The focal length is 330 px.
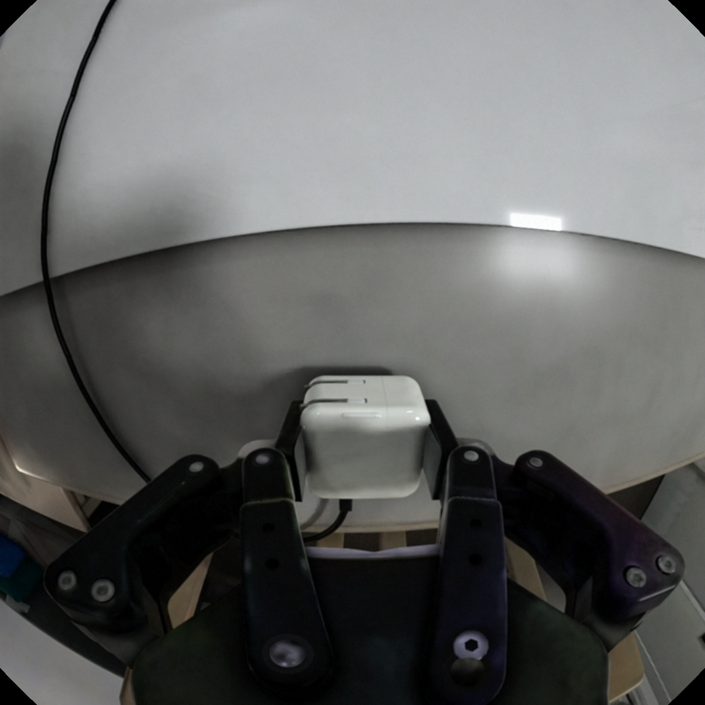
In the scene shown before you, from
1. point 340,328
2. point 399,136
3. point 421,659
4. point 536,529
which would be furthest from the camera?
point 340,328

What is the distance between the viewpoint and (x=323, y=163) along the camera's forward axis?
0.105 meters

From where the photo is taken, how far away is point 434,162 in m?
0.104

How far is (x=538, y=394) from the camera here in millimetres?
142

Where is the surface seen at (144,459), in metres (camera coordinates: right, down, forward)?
(-0.122, 0.062, 0.157)

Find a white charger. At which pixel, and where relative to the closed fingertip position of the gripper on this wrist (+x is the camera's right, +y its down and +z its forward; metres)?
(367, 417), offset (0.000, -0.006, -0.029)

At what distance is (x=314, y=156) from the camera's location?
0.104 metres

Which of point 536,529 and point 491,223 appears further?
point 491,223

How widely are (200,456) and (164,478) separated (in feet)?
0.044

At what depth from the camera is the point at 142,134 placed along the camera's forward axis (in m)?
0.096

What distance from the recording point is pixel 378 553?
0.057 m

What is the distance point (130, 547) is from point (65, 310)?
5.87 inches

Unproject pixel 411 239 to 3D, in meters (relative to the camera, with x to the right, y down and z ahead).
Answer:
(0.023, -0.044, 0.120)

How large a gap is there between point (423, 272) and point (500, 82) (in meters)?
0.092

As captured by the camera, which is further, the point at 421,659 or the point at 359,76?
the point at 359,76

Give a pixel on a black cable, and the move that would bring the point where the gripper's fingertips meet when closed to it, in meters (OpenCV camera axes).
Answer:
(101, 419), offset (-0.145, 0.011, 0.011)

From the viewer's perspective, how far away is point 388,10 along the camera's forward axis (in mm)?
81

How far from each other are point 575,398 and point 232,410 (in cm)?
17.4

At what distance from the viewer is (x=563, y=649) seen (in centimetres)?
2.9
